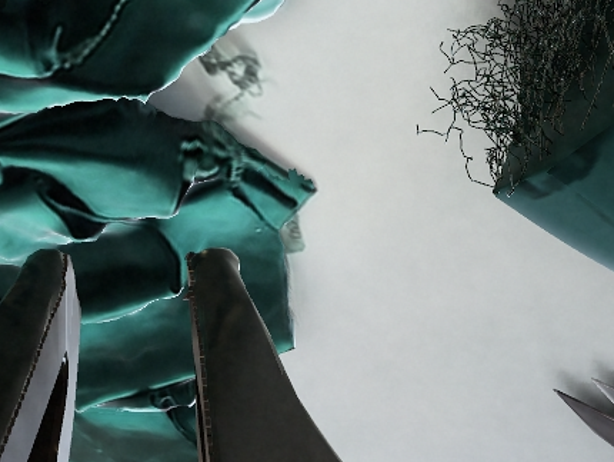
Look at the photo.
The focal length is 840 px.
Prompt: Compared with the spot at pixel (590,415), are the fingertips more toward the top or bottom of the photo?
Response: top

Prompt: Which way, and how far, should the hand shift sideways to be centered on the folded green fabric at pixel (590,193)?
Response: 86 mm right

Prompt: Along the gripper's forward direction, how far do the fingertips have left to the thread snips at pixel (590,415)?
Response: 86 mm

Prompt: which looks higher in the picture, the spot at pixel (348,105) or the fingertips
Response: the spot at pixel (348,105)

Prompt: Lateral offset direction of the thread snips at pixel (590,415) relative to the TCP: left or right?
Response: right

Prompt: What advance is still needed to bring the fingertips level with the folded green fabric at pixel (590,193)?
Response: 43 mm

